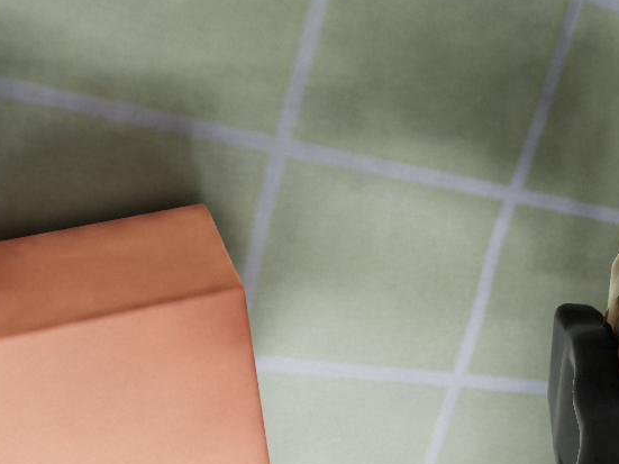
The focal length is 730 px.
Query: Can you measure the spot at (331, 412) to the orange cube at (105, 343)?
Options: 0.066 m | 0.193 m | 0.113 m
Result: 0.066 m
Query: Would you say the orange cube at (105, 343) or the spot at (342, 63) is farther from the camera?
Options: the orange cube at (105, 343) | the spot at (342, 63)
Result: the spot at (342, 63)
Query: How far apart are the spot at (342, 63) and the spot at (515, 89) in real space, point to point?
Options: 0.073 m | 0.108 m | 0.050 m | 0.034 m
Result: 0.034 m
